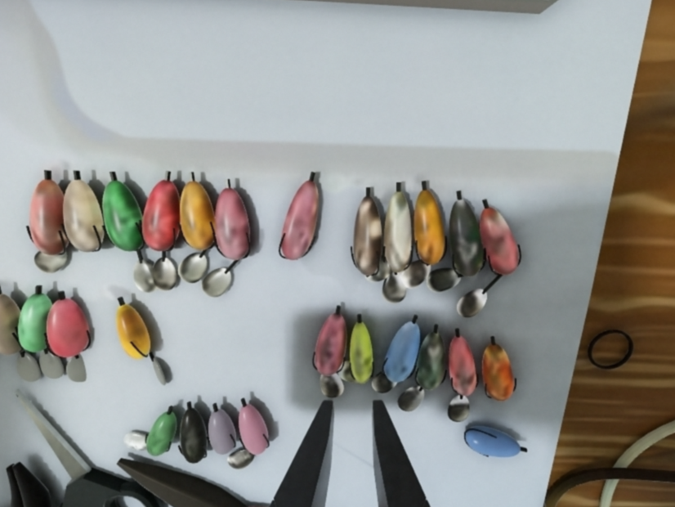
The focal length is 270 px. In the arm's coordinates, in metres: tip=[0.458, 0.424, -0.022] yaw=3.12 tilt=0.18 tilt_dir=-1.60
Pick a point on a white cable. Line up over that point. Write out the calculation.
White cable: at (628, 455)
Spot straight below the gripper: (354, 356)
Offset right in the picture ≈ 0.163 m
Offset up in the picture ≈ -0.074 m
Picture right, in the arm's axes = (cos(yaw), sin(yaw)) = (cos(3.12), sin(3.12)) = (-1.000, 0.022)
Picture up, in the arm's axes = (-sin(yaw), cos(yaw)) = (-0.022, -1.000)
Move = offset right * picture right + offset up * picture up = 0.163 * (-1.000, 0.022) + (-0.074) * (-0.022, -1.000) = (-0.161, 0.078) m
Goal = tip + move = (0.458, 0.424) + (-0.161, 0.078) = (0.297, 0.502) m
Length of the move = sqrt((-0.161)^2 + 0.078^2) = 0.179 m
Lined up before moving (within 0.02 m)? 0.179 >= 0.02, so no
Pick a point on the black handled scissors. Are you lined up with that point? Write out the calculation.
Black handled scissors: at (92, 500)
Spot straight below the gripper: (354, 356)
Offset right in the picture ≈ -0.158 m
Offset up in the picture ≈ -0.099 m
Picture right, in the arm's axes = (cos(yaw), sin(yaw)) = (cos(3.12), sin(3.12)) = (-1.000, 0.022)
Picture up, in the arm's axes = (-sin(yaw), cos(yaw)) = (-0.022, -1.000)
Move = offset right * picture right + offset up * picture up = -0.158 * (-1.000, 0.022) + (-0.099) * (-0.022, -1.000) = (0.160, 0.096) m
Goal = tip + move = (0.458, 0.424) + (0.160, 0.096) = (0.618, 0.520) m
Length of the move = sqrt(0.160^2 + 0.096^2) = 0.187 m
Lined up (within 0.02 m)? 0.187 >= 0.02, so no
